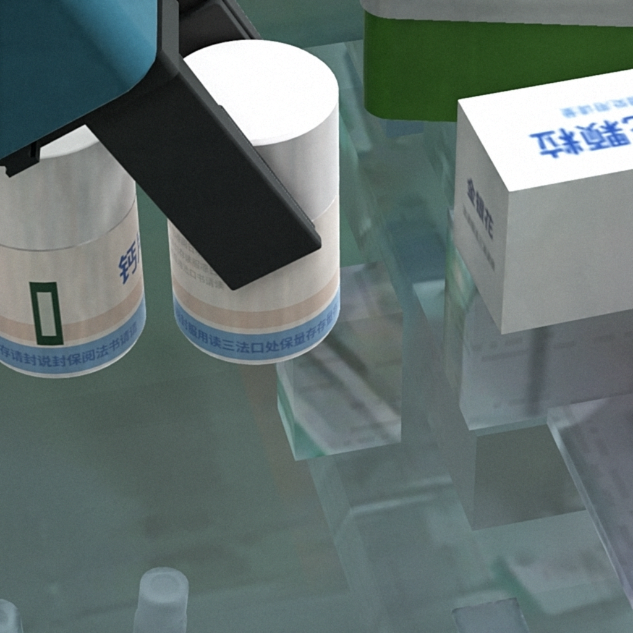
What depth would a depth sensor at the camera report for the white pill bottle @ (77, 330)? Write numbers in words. fifty-two centimetres
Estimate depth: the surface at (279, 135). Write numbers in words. forty-nine centimetres
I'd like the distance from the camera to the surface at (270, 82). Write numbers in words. fifty centimetres
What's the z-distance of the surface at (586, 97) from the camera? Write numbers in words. fifty-four centimetres
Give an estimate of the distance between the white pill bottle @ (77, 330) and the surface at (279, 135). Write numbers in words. seven centimetres
